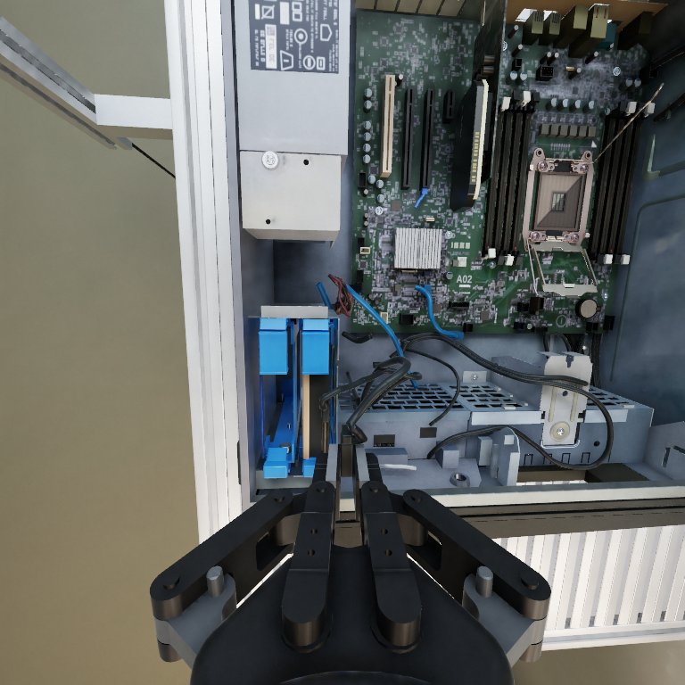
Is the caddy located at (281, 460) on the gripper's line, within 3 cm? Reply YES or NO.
NO.

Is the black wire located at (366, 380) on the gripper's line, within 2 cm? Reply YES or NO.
NO.

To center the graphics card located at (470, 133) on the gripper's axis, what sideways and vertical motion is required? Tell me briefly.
Roughly 10.9 cm to the right and 22.7 cm up.

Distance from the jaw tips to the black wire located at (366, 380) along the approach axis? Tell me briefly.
5.0 cm forward.

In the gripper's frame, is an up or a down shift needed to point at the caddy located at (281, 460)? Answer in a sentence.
To aim directly at the caddy located at (281, 460), the end effector must shift, in its own frame, down.

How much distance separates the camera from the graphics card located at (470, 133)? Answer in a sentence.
The camera is 28.3 cm from the graphics card located at (470, 133).

